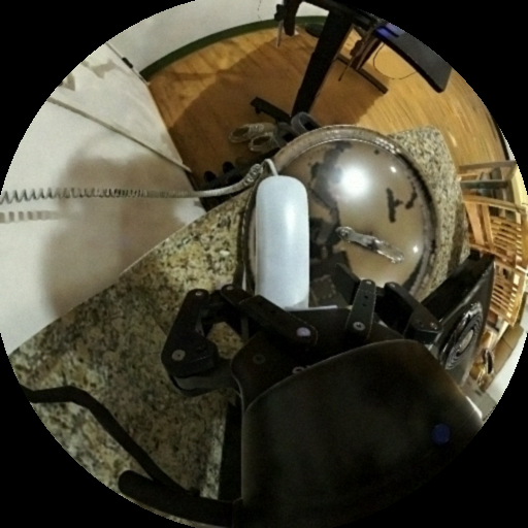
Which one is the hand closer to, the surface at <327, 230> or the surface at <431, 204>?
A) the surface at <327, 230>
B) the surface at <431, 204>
A)
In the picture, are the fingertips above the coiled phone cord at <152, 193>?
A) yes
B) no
B)
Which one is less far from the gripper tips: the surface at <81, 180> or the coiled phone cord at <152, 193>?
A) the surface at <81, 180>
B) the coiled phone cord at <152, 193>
B)
